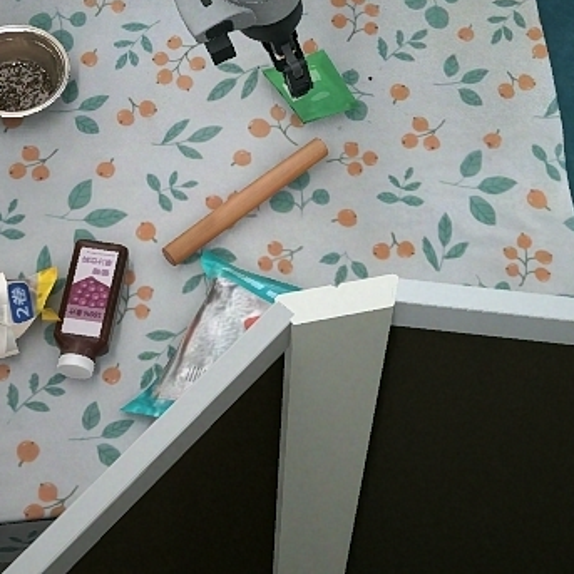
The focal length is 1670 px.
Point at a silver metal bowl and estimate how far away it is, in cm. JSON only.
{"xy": [52, 61], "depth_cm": 206.6}
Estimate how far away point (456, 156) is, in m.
2.092
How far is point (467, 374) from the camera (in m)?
0.936
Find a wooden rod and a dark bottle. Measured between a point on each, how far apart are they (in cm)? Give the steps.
Wooden rod: pixel (221, 220), depth ≈ 199.0 cm
Dark bottle: pixel (87, 268), depth ≈ 192.6 cm
Gap in the image plane ≈ 15.7 cm
Depth gap = 199.0 − 192.6 = 6.4 cm
Distance = √(gap in the image plane² + depth gap²) = √(15.7² + 6.4²) = 17.0 cm
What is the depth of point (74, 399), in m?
1.893
